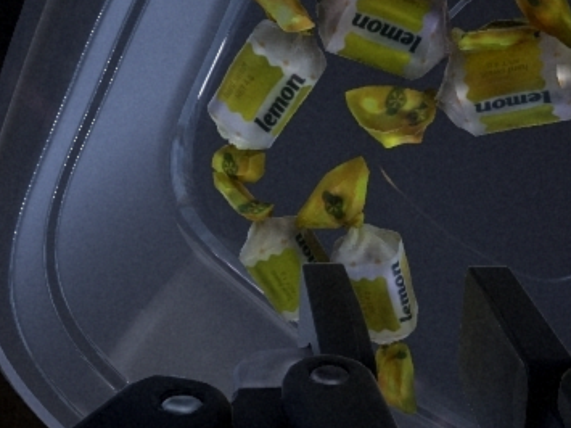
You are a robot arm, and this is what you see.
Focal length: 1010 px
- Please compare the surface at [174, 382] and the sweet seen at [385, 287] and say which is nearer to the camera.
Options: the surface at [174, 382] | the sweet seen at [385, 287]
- the surface at [174, 382]
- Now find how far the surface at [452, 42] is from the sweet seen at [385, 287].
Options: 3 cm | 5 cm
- 5 cm
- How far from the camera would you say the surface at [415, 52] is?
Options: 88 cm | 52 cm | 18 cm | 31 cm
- 18 cm
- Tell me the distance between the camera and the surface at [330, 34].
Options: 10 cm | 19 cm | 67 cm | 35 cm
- 19 cm
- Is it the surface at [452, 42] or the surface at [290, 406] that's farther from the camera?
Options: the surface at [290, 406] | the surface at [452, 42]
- the surface at [452, 42]
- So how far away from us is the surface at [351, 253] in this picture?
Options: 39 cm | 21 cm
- 21 cm
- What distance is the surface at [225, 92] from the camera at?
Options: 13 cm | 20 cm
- 20 cm
